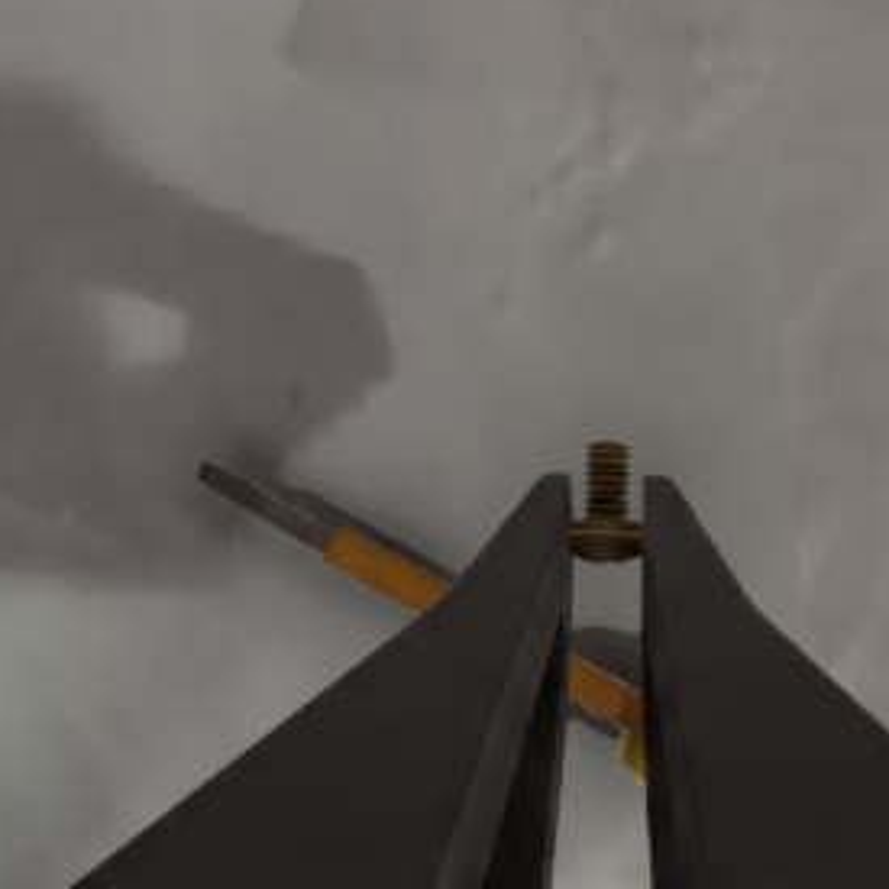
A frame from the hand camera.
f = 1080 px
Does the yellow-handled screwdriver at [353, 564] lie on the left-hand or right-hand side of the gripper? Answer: It's left for the yellow-handled screwdriver at [353, 564].
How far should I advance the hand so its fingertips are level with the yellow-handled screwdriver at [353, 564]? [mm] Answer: 22 mm from the fingertips.
